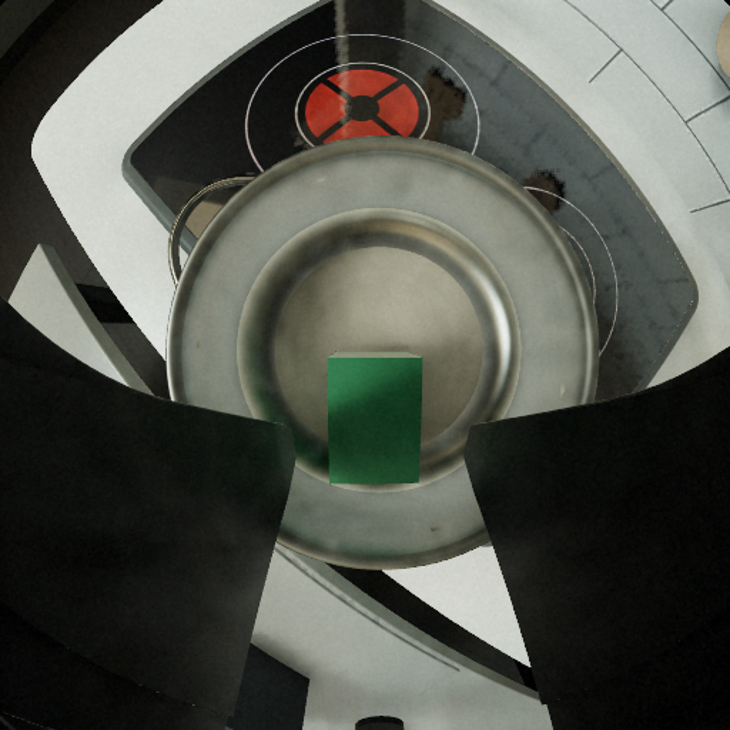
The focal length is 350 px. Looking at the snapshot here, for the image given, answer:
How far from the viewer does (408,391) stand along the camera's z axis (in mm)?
99

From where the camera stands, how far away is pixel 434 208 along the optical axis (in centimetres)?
11.7

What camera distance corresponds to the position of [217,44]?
127 millimetres

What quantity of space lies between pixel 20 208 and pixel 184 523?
1.332 m

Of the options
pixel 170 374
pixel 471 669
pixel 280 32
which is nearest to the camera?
pixel 170 374

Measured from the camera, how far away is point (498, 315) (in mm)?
135

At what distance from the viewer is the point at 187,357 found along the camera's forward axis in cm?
8.9

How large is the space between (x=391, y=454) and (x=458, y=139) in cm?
13.4

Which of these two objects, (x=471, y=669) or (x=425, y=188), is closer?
(x=425, y=188)

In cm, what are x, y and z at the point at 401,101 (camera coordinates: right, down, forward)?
(1.7, -11.9, 12.9)

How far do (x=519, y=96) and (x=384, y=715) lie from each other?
640 mm

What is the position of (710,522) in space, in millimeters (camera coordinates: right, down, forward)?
(31, 14, 18)

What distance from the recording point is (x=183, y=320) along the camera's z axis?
86mm

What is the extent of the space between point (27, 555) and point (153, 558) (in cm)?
1.7

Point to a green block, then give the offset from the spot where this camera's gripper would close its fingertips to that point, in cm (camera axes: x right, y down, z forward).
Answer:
(355, 399), offset (-0.7, -1.1, 0.5)

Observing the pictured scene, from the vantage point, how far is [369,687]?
297 mm

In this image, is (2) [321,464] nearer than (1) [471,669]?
Yes

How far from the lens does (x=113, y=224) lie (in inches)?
5.37
